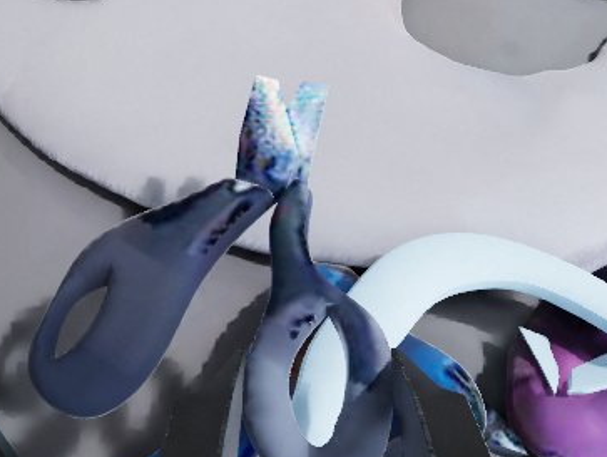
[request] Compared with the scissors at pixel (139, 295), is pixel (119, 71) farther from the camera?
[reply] yep
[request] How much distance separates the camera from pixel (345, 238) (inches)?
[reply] about 10.9 in
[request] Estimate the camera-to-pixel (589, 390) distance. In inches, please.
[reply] about 8.8 in
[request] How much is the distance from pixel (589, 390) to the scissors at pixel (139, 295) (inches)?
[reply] about 8.2 in
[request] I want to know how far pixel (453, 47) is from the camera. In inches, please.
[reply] about 15.4 in
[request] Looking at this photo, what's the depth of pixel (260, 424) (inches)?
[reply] about 5.3 in
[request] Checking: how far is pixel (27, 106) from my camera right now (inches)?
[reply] about 13.4 in
